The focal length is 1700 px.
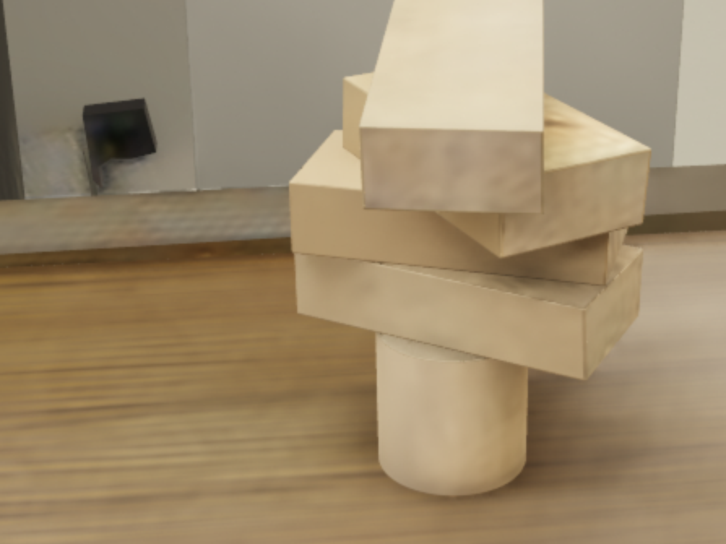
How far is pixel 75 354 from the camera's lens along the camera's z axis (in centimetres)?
38.6

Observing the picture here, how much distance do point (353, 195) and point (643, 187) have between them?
0.06 meters

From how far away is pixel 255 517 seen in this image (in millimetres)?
325

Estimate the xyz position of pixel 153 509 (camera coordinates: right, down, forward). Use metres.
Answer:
(-0.040, 0.046, 0.328)

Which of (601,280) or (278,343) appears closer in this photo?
(601,280)

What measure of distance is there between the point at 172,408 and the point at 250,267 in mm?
71

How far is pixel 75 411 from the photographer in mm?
362

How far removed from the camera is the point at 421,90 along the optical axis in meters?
0.28

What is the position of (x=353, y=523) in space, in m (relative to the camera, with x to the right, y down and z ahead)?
(-0.002, 0.048, 0.322)

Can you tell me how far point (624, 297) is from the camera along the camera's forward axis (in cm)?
32.0

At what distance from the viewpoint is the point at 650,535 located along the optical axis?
12.46 inches

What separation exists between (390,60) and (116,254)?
0.535 ft

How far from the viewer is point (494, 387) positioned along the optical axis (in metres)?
0.32

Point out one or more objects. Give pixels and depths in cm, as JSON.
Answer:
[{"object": "wooden block", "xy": [528, 306], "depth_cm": 30.7}, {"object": "rectangular block", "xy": [458, 62], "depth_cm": 28.9}, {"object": "wooden cylinder", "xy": [436, 423], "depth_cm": 32.3}]

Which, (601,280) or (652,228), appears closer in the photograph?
(601,280)

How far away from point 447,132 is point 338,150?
0.07 metres

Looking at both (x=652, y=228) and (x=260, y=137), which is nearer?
(x=652, y=228)

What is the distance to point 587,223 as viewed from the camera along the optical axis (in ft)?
0.95
